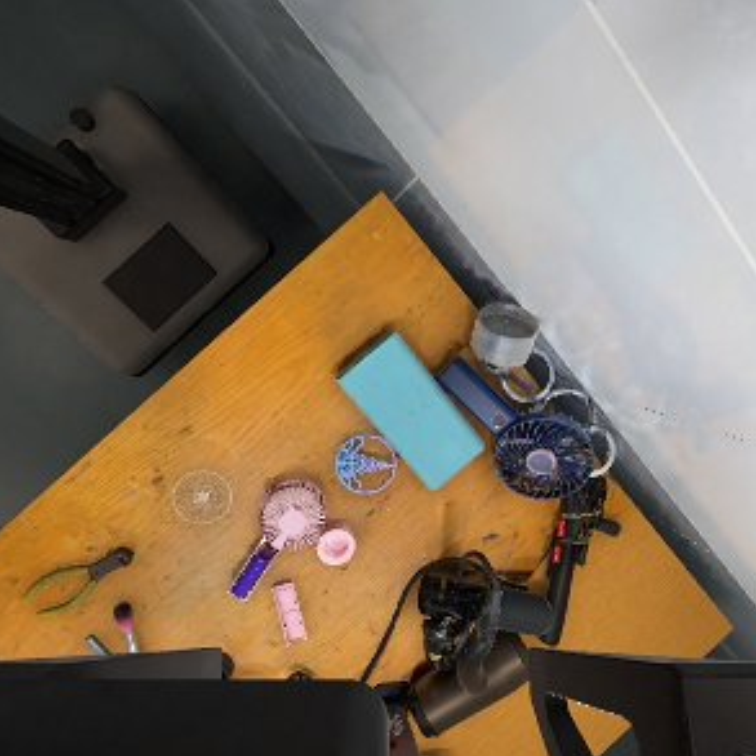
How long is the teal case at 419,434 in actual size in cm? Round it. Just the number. 17
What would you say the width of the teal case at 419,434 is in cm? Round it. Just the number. 8
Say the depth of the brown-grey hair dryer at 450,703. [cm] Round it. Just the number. 56
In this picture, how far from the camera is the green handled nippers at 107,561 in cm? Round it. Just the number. 52
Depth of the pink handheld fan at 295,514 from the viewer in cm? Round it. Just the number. 52
